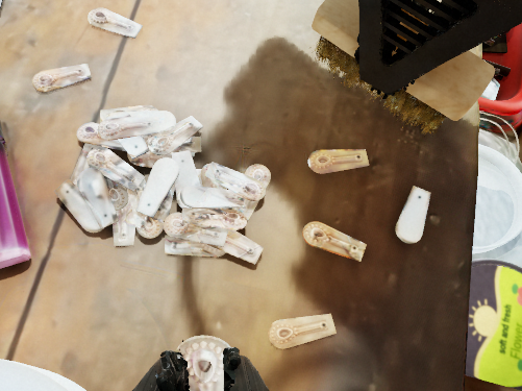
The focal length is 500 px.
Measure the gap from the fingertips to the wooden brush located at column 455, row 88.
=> 6.6 in.
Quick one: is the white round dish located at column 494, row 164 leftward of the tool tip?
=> Nope.
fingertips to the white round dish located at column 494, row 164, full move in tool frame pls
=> Right by 8.7 in; down by 2.8 in; forward by 12.3 in.
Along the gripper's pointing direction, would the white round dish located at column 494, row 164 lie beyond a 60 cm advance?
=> Nope.
